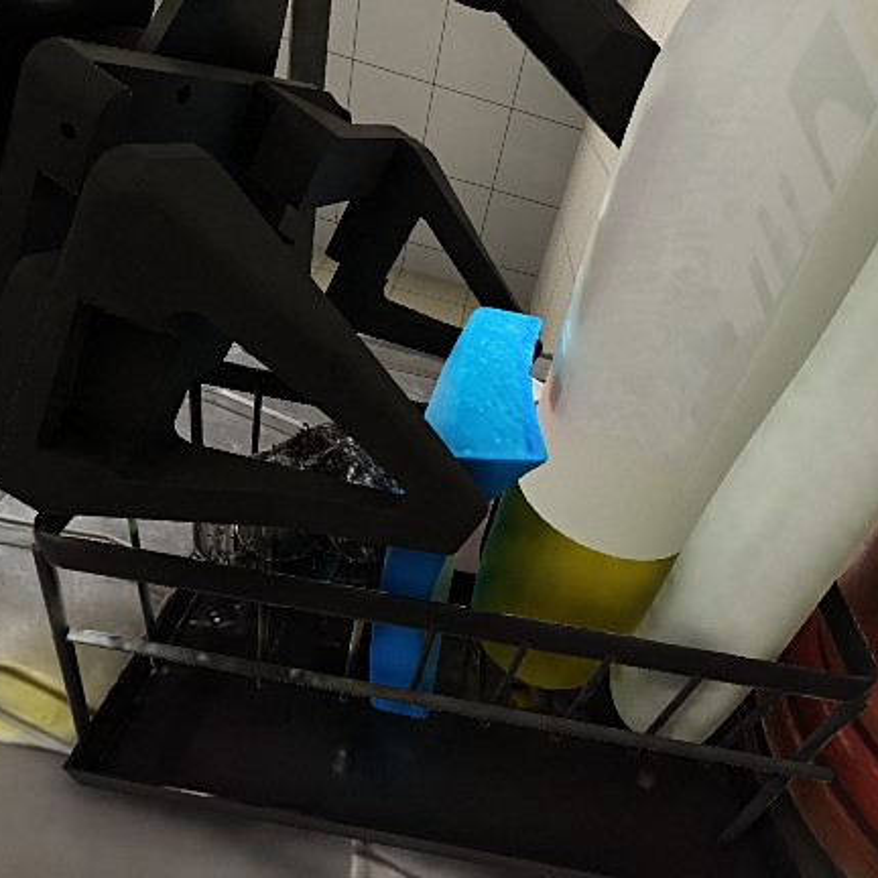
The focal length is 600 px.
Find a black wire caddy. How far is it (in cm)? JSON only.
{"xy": [529, 775], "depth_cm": 22.2}
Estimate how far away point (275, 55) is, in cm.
15.1
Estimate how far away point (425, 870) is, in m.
0.19
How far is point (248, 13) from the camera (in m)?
0.13
